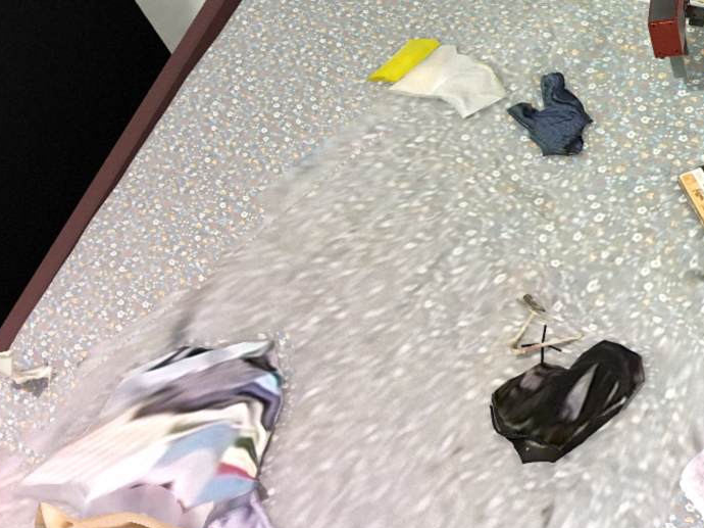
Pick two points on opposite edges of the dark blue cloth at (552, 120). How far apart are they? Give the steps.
True span ≈ 11.4 cm
Edges: (530, 139), (579, 99)
Span in pixels = √((579 - 530)² + (139 - 99)²) = 63 px
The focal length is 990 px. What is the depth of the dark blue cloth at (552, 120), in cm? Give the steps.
Distance from the camera = focal length × true span / span in pixels = 990 × 11.4 / 63 = 179.1 cm
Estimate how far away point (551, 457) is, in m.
1.442
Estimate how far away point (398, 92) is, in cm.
184.4
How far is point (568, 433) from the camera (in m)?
1.439
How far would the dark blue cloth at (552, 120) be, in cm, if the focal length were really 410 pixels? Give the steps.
Distance from the camera = focal length × true span / span in pixels = 410 × 11.4 / 63 = 74.2 cm
